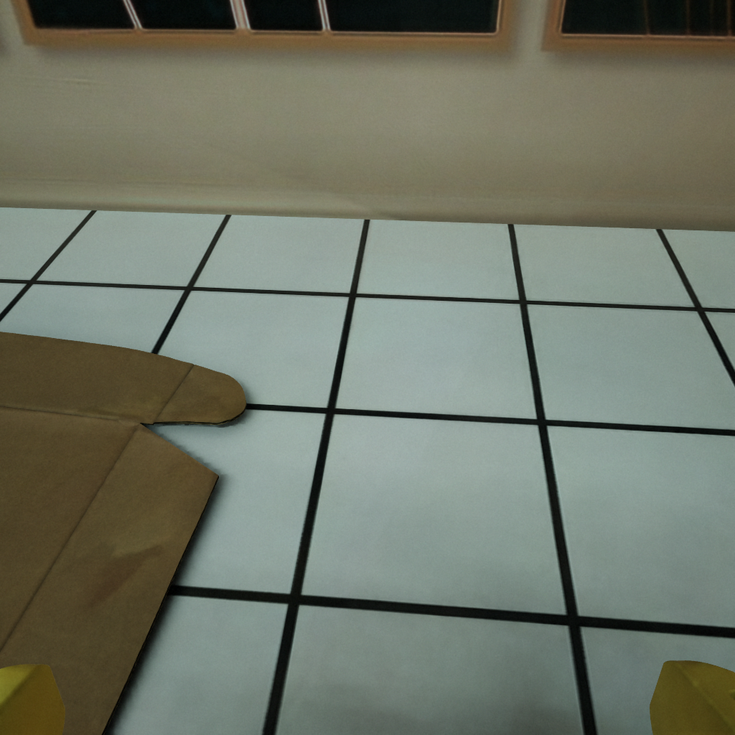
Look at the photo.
### The spot at 285,707 — depth (centimeters)? Format: JSON
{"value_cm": 21.5}

### The spot at 667,615 — depth (centimeters)? Format: JSON
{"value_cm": 23.7}

### The spot at 127,701 — depth (centimeters)? Format: JSON
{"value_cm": 21.7}

### The spot at 217,436 — depth (centimeters)? Format: JSON
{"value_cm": 30.9}

### The spot at 173,90 — depth (centimeters)? Format: JSON
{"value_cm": 47.2}

### The spot at 45,512 — depth (centimeters)? Format: JSON
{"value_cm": 27.0}

### What's the length of the vector from the spot at 173,90 to the spot at 667,615 (centimeters)? Format: JSON
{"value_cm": 44.2}

### Estimate the camera's range to the spot at 320,141. (Unit: centimeters) Format: JSON
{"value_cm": 48.5}

